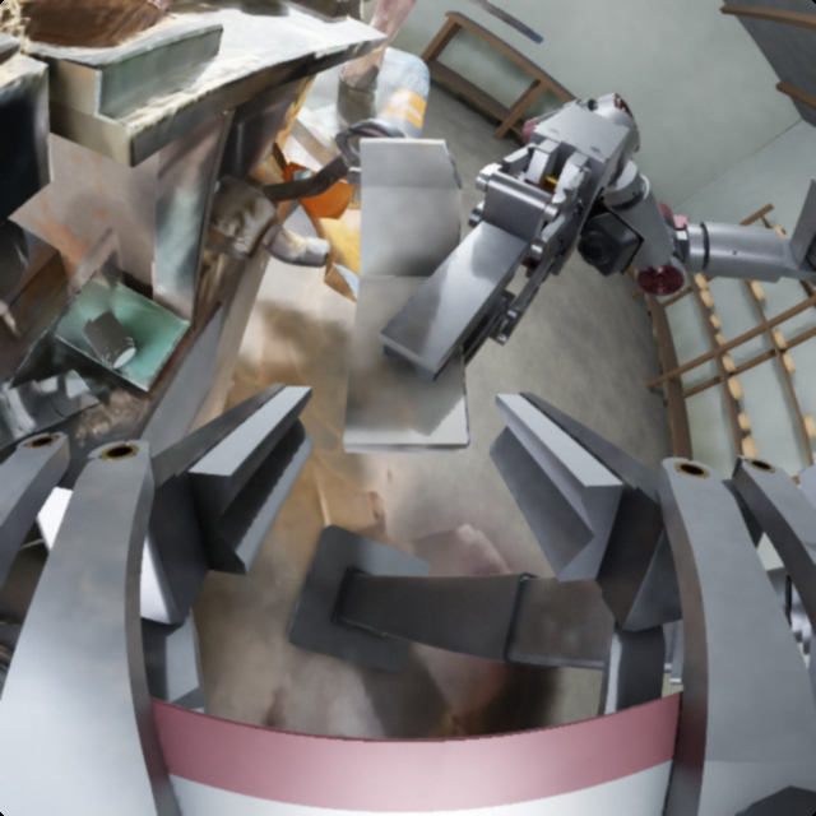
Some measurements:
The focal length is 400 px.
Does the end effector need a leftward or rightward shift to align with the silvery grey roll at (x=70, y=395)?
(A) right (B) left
B
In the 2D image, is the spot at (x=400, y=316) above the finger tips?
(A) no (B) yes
B
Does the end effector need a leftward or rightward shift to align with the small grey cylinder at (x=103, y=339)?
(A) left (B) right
A
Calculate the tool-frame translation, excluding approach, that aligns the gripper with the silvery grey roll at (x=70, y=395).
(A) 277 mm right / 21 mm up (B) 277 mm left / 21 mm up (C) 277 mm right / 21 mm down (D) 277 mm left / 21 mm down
D
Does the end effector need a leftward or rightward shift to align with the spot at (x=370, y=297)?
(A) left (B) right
A
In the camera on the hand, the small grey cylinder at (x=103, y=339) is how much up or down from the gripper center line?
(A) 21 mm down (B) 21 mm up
B
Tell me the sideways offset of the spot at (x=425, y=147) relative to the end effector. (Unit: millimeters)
7 mm right.
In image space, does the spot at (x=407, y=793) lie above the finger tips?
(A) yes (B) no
B
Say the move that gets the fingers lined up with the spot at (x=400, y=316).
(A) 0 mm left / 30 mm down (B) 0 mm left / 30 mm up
B
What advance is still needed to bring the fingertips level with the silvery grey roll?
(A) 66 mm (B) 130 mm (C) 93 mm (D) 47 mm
B
